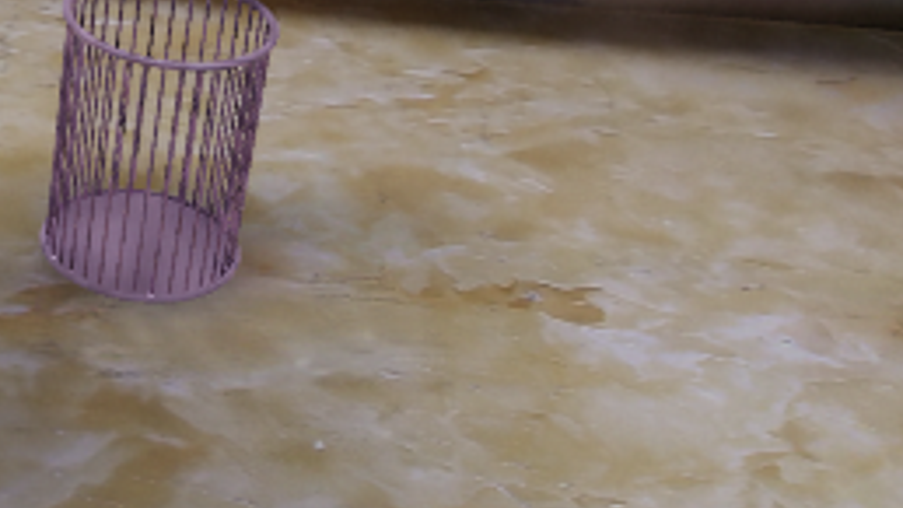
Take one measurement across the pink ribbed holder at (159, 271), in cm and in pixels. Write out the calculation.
Physical size ≈ 7.2 cm
Opposite edges: (56, 124), (251, 149)
Apparent size = √((251 − 56)² + (149 − 124)²) = 197 px
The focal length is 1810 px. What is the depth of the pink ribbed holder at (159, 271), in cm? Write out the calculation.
Distance = focal length × physical size / apparent size = 1810 × 7.2 / 197 = 66.2 cm
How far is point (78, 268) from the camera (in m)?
0.68
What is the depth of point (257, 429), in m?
0.61
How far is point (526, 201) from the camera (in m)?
0.78
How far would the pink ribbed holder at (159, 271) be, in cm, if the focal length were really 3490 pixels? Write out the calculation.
Distance = focal length × physical size / apparent size = 3490 × 7.2 / 197 = 127.6 cm
